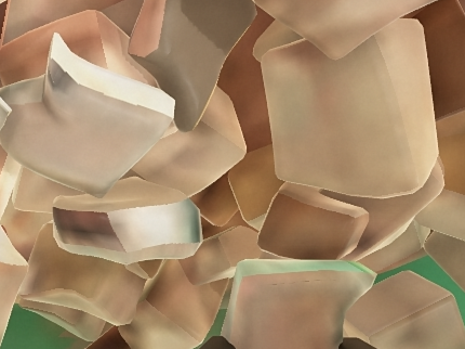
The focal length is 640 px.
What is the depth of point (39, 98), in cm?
9.2
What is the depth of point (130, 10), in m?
0.112
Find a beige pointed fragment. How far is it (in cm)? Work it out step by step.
Position in the image: (108, 121)
Edges: (11, 84), (143, 155)
Size in pixels = √((143 − 11)² + (155 − 84)²) = 150 px
Real size ≈ 2.2 cm
Depth = focal length × real size ÷ size in pixels = 640 × 2.2 ÷ 150 = 9.4 cm
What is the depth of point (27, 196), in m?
0.135
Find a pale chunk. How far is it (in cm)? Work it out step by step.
Position in the image: (82, 220)
Edges: (53, 229), (200, 212)
Size in pixels = √((200 − 53)² + (229 − 212)²) = 148 px
Real size ≈ 2.6 cm
Depth = focal length × real size ÷ size in pixels = 640 × 2.6 ÷ 148 = 11.2 cm
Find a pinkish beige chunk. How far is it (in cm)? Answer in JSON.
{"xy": [304, 321], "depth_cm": 9.9}
